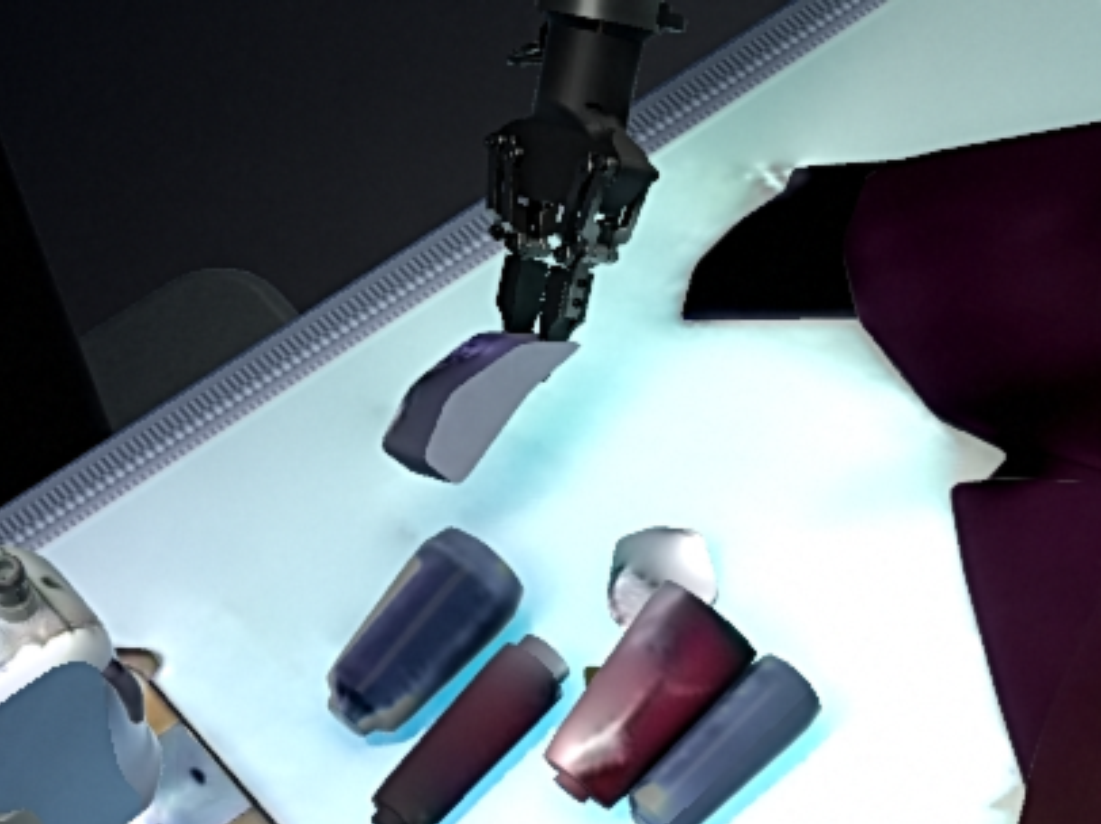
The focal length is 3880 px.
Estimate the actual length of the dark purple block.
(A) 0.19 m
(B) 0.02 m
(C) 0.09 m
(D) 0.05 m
C

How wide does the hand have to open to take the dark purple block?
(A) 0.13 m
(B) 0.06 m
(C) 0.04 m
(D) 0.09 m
C

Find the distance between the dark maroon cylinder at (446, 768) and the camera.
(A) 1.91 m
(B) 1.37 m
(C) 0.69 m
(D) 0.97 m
A

